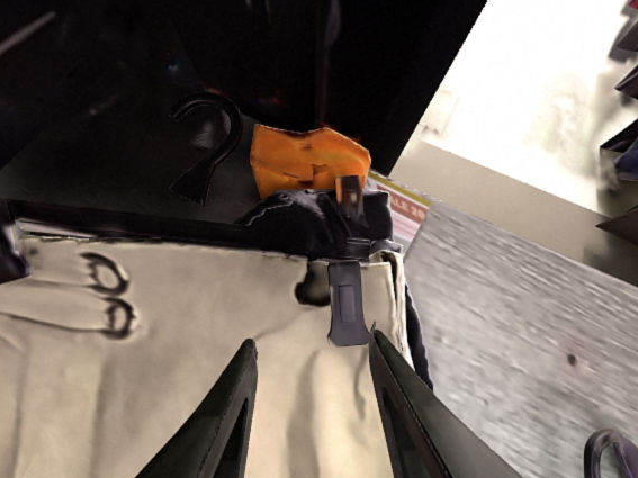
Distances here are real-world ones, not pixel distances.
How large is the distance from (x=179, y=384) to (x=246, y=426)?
0.434 feet

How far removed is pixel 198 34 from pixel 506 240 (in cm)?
45.7

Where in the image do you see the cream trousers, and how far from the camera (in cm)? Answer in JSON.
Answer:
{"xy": [400, 286], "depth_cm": 18.6}

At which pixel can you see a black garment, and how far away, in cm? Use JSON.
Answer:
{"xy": [319, 236], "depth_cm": 17.1}

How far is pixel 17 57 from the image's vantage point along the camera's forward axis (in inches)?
14.38

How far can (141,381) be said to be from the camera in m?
0.18

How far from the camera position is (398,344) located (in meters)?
0.18

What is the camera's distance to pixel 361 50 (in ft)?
0.58

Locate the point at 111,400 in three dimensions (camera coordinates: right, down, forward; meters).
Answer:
(-0.161, 0.126, 0.176)

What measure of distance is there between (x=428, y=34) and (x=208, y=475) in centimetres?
22.9

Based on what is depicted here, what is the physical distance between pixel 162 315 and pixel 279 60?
0.31 m

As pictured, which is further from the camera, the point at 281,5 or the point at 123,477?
the point at 281,5

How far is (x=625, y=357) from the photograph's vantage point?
228 mm

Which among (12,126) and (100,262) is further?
(12,126)

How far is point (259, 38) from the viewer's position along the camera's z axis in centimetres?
27.1

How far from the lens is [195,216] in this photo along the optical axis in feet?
0.84

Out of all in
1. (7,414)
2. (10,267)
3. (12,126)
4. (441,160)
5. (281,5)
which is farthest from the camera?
(441,160)

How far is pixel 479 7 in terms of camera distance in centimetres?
13.1

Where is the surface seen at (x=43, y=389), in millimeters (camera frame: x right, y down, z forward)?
(-218, 119, 178)
